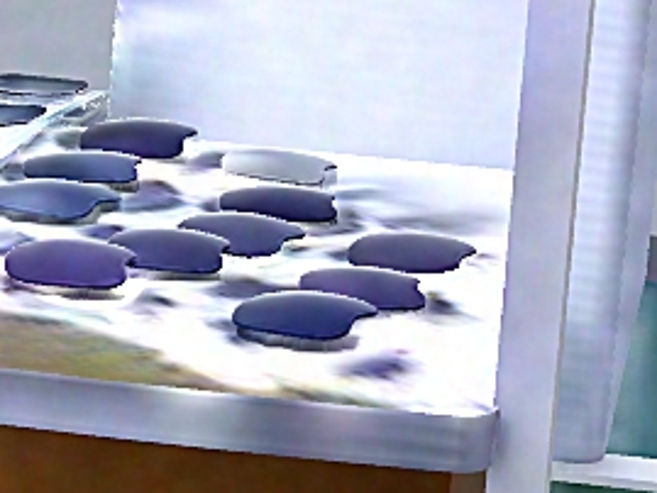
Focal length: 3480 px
Estimate the distance from the camera to the dark rounded disc at 294,198. Reply in plain English. Somewhere near 1.93 m.
Estimate the distance from the camera to pixel 3,191. Reply in plain English. Somewhere near 1.91 m.
Estimate the distance from the camera to pixel 45,386. Reply in plain English. Somewhere near 1.64 m.
Estimate the distance from the camera to pixel 631,145. Reply in plain English. Somewhere near 2.12 m.
Estimate the distance from the camera to pixel 445,242. Reply in plain English. Somewhere near 1.86 m.
Estimate the distance from the camera to pixel 321,103. Reply in plain English. Somewhere near 2.13 m.
Camera-to-pixel 98,252 range? Reply in plain English. 1.78 m, roughly.
Estimate how far from the lens pixel 6,154 is. Reply in plain English. 2.42 m.
